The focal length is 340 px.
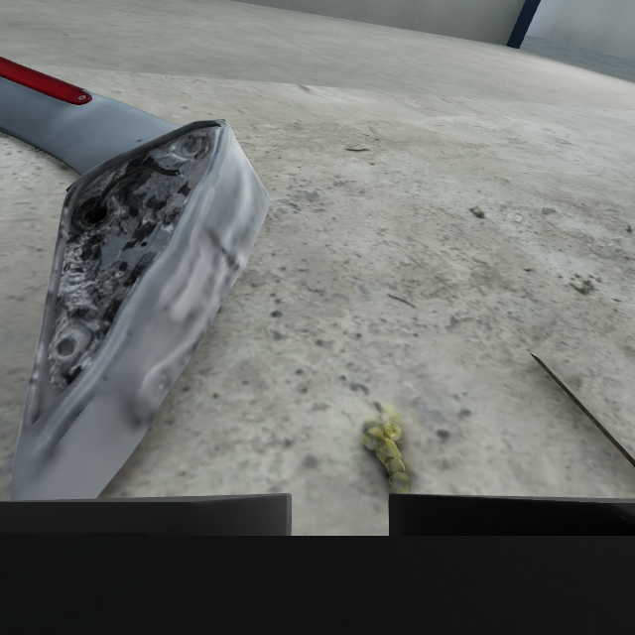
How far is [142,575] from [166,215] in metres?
0.234

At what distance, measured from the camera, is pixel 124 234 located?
0.727ft

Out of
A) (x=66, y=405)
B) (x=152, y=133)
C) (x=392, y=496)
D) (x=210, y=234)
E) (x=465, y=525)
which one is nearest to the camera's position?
(x=465, y=525)

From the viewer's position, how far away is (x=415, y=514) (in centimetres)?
6.9

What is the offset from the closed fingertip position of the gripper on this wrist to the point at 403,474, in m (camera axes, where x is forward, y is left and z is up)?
(0.131, -0.050, -0.048)

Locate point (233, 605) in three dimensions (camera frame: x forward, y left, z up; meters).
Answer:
(0.018, 0.004, -0.015)

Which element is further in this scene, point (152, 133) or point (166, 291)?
point (152, 133)

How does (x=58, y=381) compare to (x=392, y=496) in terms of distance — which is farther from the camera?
(x=58, y=381)

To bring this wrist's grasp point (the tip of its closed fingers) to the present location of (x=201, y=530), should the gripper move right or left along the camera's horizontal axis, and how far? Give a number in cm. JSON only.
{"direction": "left", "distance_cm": 1.6}

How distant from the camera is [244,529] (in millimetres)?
43

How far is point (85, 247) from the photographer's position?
0.724ft

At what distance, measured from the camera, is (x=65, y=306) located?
0.203 meters

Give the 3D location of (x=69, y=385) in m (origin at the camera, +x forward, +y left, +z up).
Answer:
(0.182, 0.131, -0.036)

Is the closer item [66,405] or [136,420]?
[66,405]

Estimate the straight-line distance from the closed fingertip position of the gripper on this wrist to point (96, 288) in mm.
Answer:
193

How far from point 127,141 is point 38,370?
380 millimetres

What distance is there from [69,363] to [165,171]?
4.60 inches

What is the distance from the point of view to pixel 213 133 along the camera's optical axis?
0.780ft

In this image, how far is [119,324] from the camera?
0.636ft

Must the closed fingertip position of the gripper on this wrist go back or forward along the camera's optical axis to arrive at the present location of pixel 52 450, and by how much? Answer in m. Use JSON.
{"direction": "forward", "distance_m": 0.075}

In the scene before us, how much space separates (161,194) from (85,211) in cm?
5.4

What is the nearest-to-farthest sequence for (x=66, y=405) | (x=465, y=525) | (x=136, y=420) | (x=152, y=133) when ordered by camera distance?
(x=465, y=525) → (x=66, y=405) → (x=136, y=420) → (x=152, y=133)

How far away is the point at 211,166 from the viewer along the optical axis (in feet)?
0.757

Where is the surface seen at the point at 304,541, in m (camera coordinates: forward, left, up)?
(0.022, 0.001, -0.014)

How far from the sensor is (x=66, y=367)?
0.619 feet

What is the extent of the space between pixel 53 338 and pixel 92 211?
86 mm

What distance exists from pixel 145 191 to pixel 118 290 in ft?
0.241
